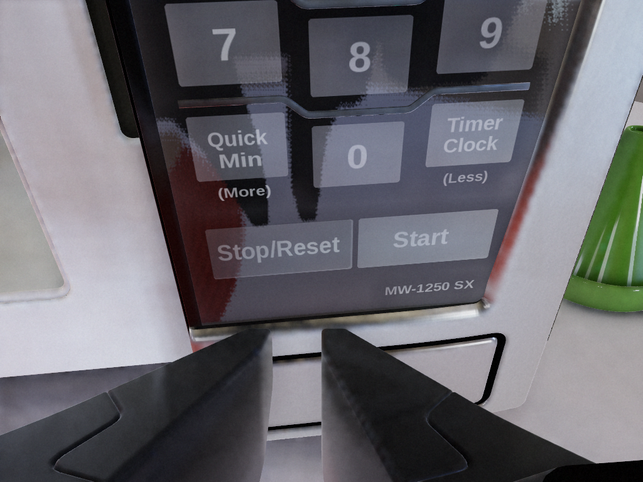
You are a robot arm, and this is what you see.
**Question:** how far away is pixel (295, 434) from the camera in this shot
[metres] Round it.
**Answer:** Looks like 0.13 m.

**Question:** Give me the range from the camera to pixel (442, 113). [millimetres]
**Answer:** Estimated at 84 mm.

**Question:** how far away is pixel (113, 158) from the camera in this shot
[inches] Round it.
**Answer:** That's 4 in.

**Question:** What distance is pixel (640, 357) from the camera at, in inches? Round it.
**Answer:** Depth: 7 in.

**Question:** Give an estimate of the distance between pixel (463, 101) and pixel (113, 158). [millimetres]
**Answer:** Just about 79 mm.

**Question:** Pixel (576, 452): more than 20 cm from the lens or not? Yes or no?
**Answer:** no

